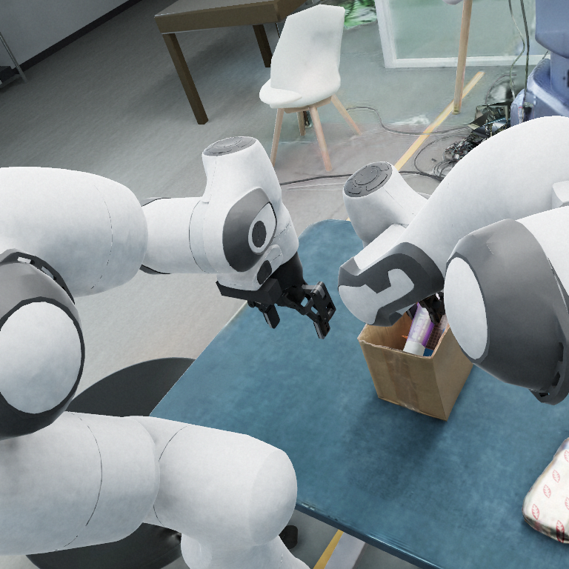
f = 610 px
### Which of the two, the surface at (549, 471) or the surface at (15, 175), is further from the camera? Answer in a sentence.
The surface at (549, 471) is the farther one.

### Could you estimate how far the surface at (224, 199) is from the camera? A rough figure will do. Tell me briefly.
0.72 meters, roughly.

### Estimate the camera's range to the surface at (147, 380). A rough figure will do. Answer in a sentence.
I'd say 1.72 meters.

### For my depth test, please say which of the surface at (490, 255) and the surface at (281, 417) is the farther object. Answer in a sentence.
The surface at (281, 417) is further.

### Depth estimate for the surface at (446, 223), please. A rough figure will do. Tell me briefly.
Roughly 0.54 meters from the viewpoint.

